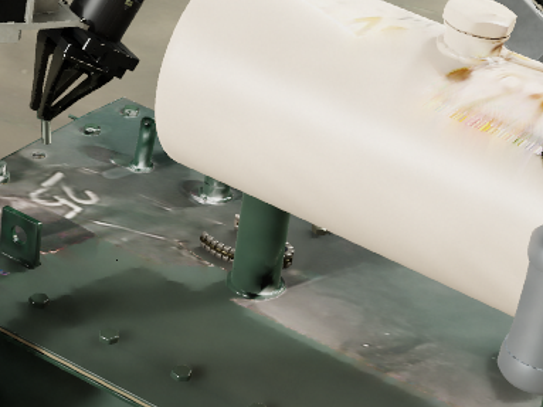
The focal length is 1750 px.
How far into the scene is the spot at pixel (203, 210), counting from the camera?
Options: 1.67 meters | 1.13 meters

1.67 meters

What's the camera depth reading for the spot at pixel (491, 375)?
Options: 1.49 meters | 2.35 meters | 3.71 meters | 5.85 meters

1.49 meters

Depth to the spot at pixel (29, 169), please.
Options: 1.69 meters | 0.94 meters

1.69 meters

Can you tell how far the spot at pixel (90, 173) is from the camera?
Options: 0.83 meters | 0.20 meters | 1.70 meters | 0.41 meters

1.70 meters

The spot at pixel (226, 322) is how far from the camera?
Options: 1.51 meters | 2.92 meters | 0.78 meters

1.51 meters

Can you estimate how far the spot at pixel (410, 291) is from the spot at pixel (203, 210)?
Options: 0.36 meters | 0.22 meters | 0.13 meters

0.22 meters

